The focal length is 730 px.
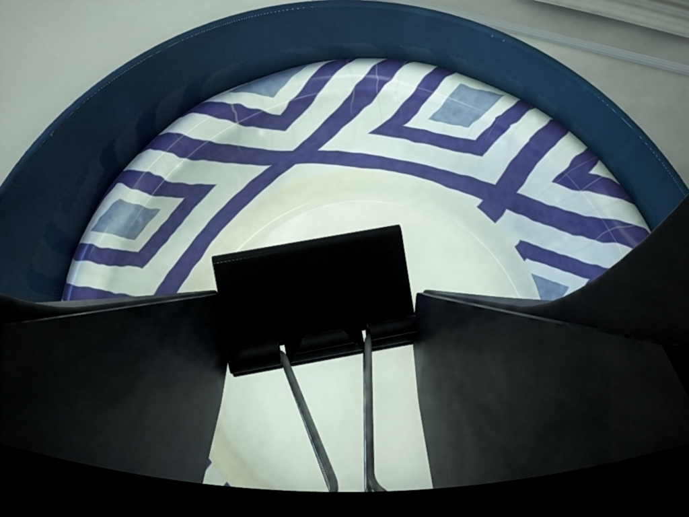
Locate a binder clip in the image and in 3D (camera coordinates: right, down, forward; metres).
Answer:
(280, 290), at (-0.011, 0.005, 0.124)

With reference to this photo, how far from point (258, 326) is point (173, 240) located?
0.249ft

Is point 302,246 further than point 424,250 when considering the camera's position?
No

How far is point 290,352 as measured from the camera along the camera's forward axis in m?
0.124

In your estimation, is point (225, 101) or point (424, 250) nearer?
point (225, 101)

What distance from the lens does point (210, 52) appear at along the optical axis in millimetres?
172

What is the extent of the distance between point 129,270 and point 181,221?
0.061ft

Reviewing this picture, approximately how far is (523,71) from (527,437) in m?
0.132

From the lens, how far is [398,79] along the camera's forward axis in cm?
17.8

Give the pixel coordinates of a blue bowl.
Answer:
(154, 100)

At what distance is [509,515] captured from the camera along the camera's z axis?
0.018 meters

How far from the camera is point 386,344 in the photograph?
12.3 cm

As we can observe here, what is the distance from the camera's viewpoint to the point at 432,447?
4.18 inches

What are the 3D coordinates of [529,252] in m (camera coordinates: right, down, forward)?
(0.050, -0.002, 0.199)

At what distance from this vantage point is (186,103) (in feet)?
0.592

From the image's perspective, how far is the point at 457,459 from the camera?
88mm

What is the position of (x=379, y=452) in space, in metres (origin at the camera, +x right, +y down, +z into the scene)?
(0.010, 0.055, 0.207)

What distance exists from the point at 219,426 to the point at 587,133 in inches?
4.98

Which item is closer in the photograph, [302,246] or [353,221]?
[302,246]
